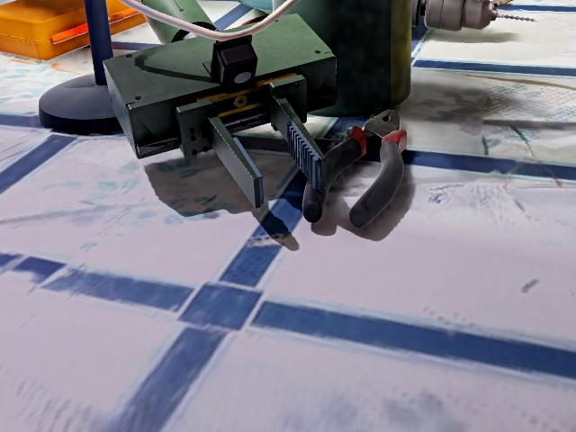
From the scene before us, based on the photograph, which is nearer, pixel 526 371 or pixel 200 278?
pixel 526 371

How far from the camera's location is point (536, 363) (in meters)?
0.41

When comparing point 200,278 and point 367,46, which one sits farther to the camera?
point 367,46

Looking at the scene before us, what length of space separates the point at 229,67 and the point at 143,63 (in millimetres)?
82

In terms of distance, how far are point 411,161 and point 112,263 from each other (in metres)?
0.23

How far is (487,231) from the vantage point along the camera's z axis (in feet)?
1.70

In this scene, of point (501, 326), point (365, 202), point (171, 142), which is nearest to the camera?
point (501, 326)

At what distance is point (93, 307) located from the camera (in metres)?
0.47

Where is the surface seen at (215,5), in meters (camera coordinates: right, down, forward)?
(-0.090, -0.260, 1.025)

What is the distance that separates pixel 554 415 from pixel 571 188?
226mm

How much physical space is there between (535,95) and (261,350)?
1.307 feet

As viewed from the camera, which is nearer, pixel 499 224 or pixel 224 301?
pixel 224 301

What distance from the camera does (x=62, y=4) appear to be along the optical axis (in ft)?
2.94

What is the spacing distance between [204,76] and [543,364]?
302 mm

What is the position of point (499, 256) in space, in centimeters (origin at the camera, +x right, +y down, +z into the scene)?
(12.4, 2.4, 49.1)

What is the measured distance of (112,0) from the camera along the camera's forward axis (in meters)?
0.92

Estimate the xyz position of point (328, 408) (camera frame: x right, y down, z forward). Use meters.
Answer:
(0.019, 0.089, 0.386)

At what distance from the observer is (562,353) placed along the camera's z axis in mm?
412

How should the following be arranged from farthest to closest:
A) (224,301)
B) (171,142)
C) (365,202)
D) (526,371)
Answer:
(171,142) > (365,202) > (224,301) > (526,371)

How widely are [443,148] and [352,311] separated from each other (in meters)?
0.22

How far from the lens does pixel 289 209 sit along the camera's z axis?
55.6cm

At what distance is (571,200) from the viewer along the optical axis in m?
0.55

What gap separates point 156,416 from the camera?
0.39 meters
